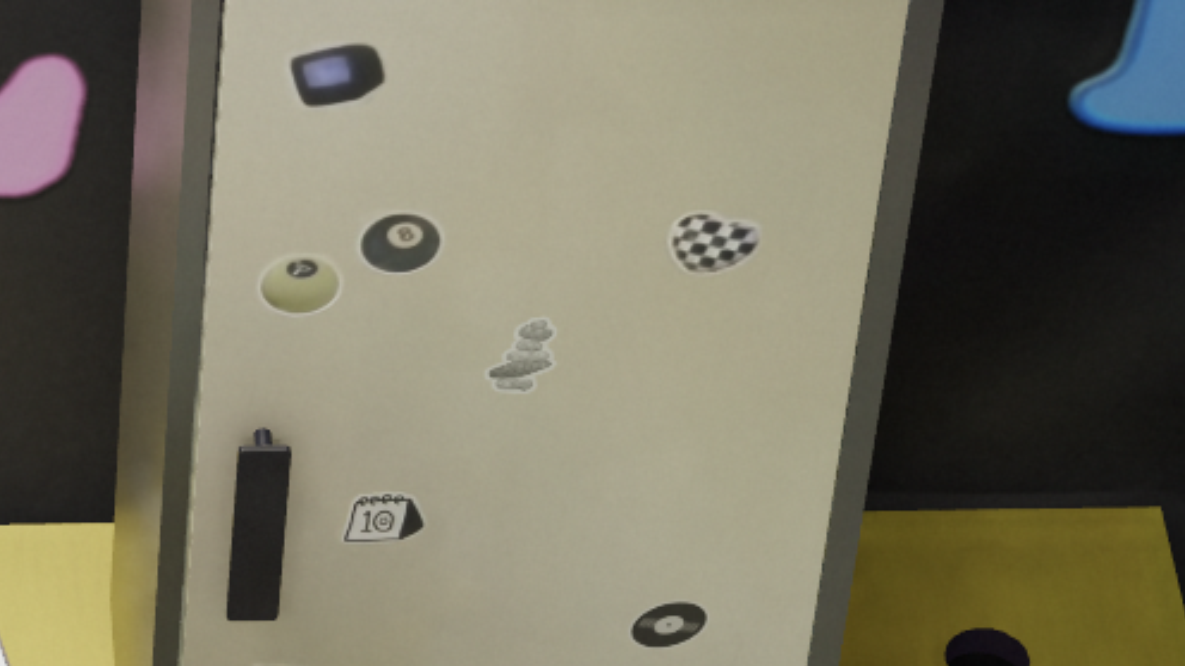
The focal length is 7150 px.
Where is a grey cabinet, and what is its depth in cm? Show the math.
Position in the image: (479, 657)
Edge pixels: (115, 504), (857, 544)
Span in pixels = √((857 - 115)² + (544 - 504)²) = 743 px
Actual span ≈ 46.4 cm
Depth = focal length × actual span / span in pixels = 7150 × 46.4 / 743 = 446.5 cm
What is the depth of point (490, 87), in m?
3.878
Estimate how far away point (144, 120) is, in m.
4.216
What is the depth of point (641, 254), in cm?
397.6
